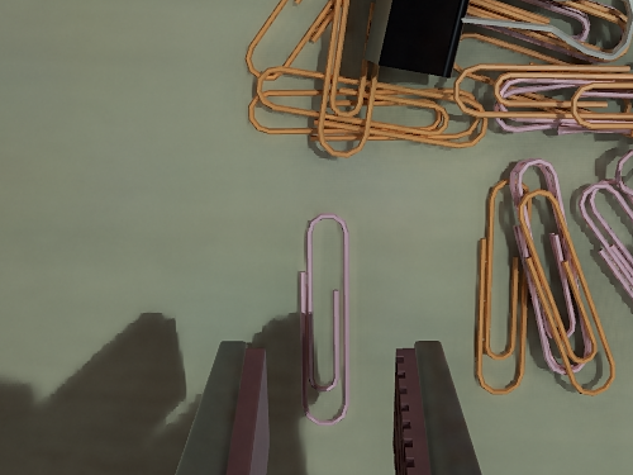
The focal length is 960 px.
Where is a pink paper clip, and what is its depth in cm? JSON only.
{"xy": [307, 278], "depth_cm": 20.4}
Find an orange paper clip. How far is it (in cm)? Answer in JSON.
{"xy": [509, 351], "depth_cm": 20.7}
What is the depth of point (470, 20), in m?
0.183
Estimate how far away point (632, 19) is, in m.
0.182
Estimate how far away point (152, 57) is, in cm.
19.5
